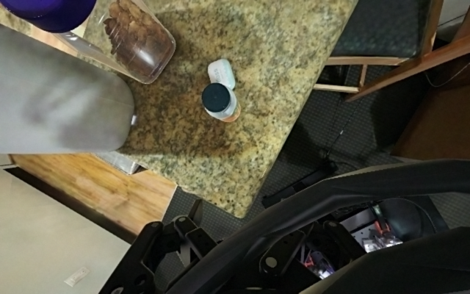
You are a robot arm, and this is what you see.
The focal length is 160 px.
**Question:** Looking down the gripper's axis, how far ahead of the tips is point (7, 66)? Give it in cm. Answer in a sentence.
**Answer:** Ignoring sideways offset, point (7, 66) is ahead of the fingertips along the tool axis by 1.0 cm.

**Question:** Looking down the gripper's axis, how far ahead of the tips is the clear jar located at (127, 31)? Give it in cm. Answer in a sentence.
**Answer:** Ignoring sideways offset, the clear jar located at (127, 31) is ahead of the fingertips along the tool axis by 7.7 cm.

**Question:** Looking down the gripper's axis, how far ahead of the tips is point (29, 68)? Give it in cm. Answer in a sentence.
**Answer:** Ignoring sideways offset, point (29, 68) is ahead of the fingertips along the tool axis by 2.7 cm.

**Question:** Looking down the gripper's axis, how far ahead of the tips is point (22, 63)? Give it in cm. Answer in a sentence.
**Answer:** Ignoring sideways offset, point (22, 63) is ahead of the fingertips along the tool axis by 2.2 cm.

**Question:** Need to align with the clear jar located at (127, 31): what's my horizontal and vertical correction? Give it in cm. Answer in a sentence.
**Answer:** To aim the arm at the clear jar located at (127, 31), jog it 15.9 cm left and 21.5 cm up.

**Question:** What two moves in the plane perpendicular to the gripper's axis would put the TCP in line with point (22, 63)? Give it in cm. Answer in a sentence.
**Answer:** Aligning the claw with point (22, 63) in the end effector's frame takes 25.0 cm left and 15.6 cm up.

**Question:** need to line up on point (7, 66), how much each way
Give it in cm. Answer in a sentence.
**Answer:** Lining up the fingers on point (7, 66) means moving them 25.1 cm left and 14.9 cm up.

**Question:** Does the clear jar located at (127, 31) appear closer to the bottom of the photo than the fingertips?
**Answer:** No.

